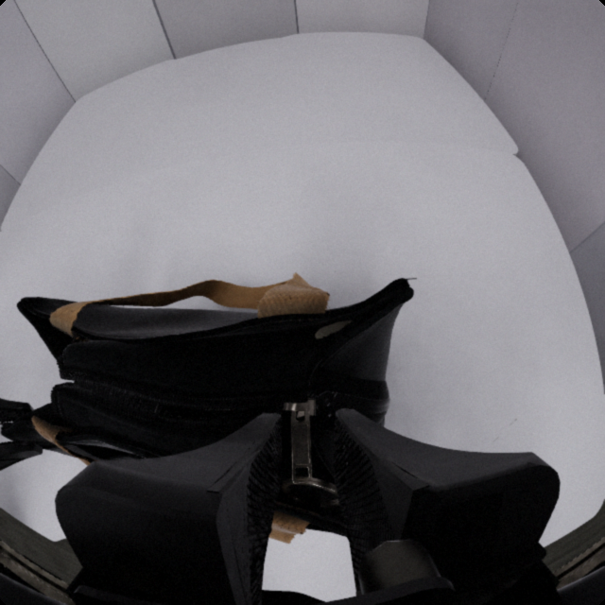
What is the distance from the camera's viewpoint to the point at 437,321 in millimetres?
291

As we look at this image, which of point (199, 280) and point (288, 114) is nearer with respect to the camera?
point (199, 280)

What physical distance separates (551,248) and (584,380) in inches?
7.61

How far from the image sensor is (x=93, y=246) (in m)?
0.37

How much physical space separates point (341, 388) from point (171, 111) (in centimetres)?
64.7

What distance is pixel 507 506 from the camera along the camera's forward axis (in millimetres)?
22

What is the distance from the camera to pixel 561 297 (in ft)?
0.94

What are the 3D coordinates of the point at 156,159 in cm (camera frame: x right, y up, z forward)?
(-25.5, 25.0, 42.4)

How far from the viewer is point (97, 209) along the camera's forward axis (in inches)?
15.64

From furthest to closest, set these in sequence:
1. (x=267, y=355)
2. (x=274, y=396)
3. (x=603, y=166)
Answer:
(x=603, y=166) → (x=267, y=355) → (x=274, y=396)

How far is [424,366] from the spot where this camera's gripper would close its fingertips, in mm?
223

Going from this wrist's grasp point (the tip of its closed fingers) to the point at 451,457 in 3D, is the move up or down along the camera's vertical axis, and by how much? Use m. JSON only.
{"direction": "up", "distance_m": 0.021}

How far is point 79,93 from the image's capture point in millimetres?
638

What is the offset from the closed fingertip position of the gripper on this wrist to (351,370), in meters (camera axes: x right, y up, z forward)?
(0.023, 0.011, 0.052)

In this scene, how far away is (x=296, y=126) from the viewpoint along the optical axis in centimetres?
41.9

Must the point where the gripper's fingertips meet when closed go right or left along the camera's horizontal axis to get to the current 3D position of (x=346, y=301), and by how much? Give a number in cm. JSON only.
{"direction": "right", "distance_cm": 4.5}

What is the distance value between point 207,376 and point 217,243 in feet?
0.88

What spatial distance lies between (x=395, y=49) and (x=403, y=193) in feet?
1.86

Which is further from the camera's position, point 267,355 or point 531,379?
point 531,379

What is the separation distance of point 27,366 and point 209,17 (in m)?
0.98

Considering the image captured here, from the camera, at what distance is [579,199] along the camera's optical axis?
0.29 m

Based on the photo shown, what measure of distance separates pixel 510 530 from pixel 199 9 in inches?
41.64

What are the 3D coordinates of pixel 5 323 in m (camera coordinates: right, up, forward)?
(-0.551, -0.039, 0.339)

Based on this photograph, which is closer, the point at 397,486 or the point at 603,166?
the point at 397,486

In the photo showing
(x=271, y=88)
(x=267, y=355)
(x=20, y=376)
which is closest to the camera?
(x=267, y=355)

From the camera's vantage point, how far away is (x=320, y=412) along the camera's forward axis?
0.10 meters

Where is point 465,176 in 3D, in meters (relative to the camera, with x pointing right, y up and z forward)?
(0.244, 0.189, 0.362)
